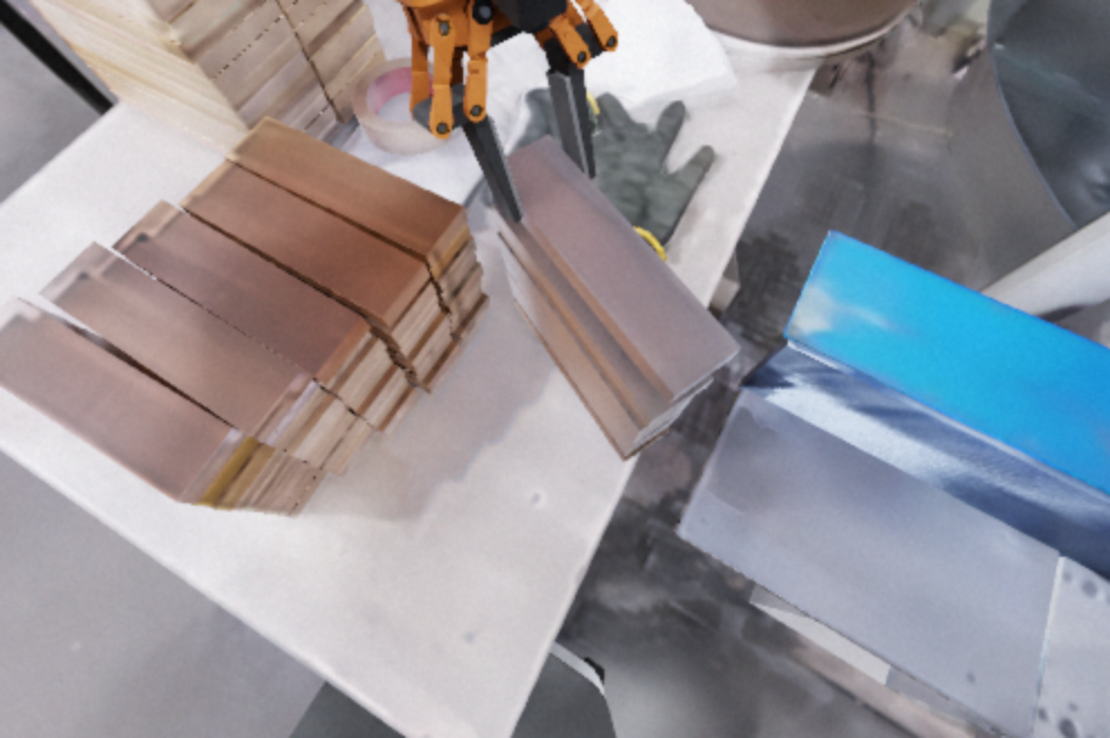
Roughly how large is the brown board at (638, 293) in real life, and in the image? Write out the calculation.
True size: about 17.5 cm
Edges: (521, 149), (706, 377)
Size in the image = sqrt((706 - 521)^2 + (377 - 149)^2) = 294 px
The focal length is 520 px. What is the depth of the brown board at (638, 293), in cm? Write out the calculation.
Depth = focal length * true size / size in the image = 520 * 17.5 / 294 = 31.0 cm
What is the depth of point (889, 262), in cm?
37.1
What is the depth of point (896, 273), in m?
0.367
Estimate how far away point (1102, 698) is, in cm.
34.3
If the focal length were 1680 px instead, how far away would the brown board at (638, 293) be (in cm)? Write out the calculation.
Depth = focal length * true size / size in the image = 1680 * 17.5 / 294 = 100.0 cm
